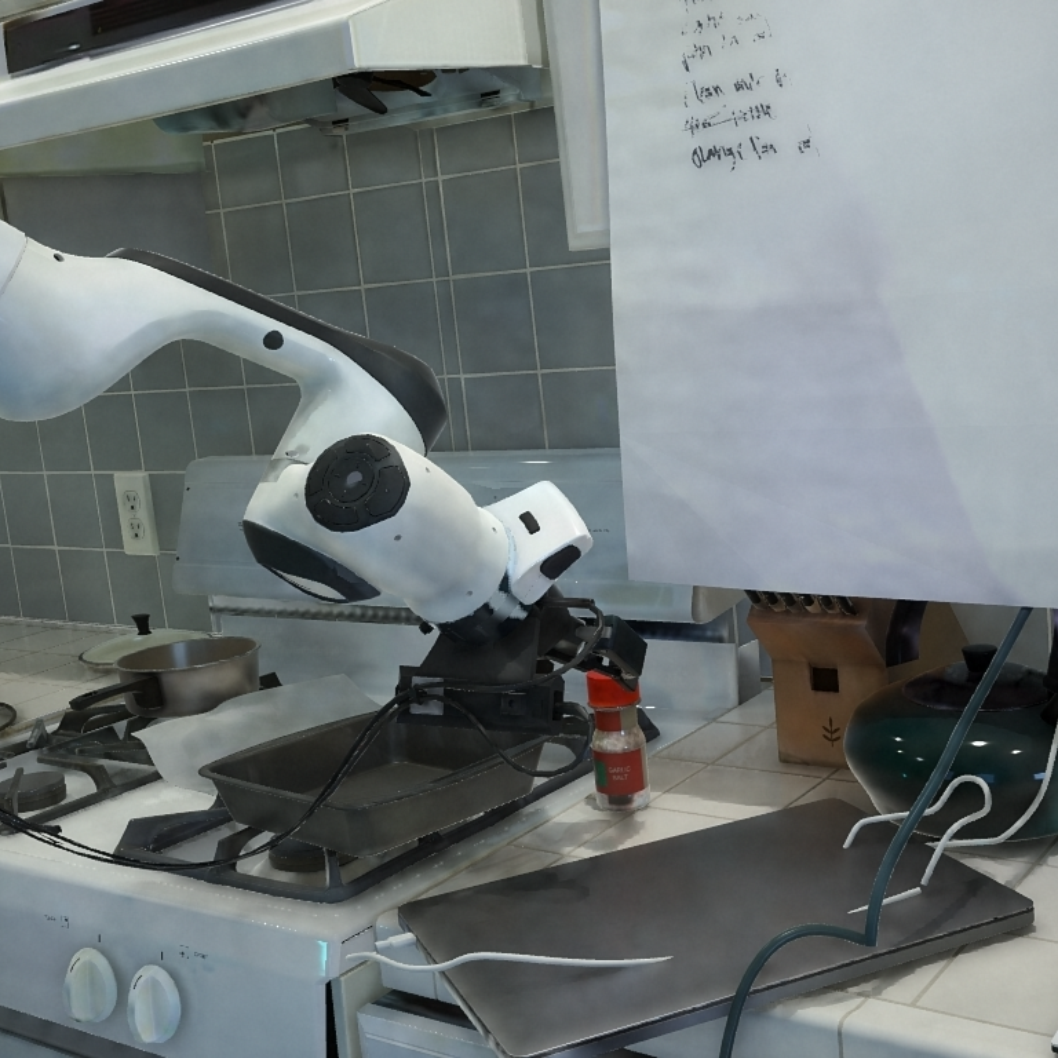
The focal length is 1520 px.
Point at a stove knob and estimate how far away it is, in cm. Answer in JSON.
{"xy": [160, 991], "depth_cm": 113.6}
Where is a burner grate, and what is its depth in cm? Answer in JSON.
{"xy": [385, 871], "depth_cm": 116.0}
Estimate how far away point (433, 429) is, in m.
1.082
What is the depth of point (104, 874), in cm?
122.4
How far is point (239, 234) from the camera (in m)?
1.899
